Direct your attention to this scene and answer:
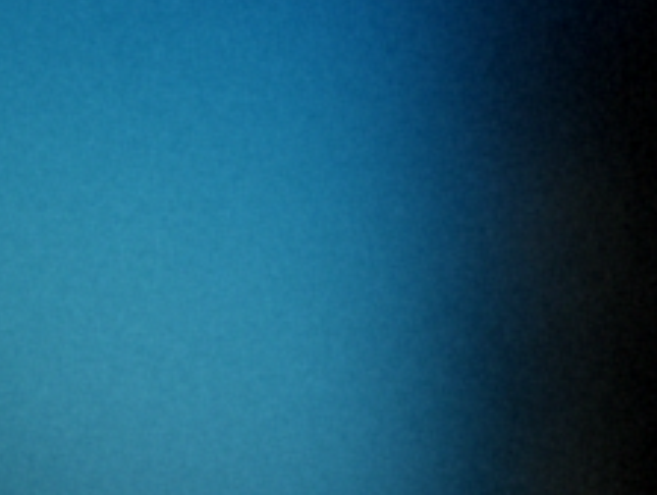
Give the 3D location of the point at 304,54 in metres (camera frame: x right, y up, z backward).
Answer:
(-0.018, 0.149, -4.038)

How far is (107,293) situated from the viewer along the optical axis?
4222 mm

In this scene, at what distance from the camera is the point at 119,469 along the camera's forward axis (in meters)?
4.287

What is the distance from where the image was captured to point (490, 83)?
3.967 metres

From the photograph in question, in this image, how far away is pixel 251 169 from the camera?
410.5 cm

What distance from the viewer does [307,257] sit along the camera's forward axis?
411.3cm

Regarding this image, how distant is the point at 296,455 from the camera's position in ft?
13.761

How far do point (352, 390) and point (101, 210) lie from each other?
0.821 ft

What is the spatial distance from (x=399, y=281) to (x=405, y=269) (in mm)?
12

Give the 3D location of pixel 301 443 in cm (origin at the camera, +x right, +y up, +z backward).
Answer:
(-2.1, -15.6, -418.7)

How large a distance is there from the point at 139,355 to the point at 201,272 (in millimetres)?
105

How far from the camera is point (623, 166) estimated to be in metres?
3.939

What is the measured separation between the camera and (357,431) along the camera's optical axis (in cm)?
415.5

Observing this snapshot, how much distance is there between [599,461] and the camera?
405.5cm

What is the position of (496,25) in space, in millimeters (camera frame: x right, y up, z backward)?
(126, 167, -3944)
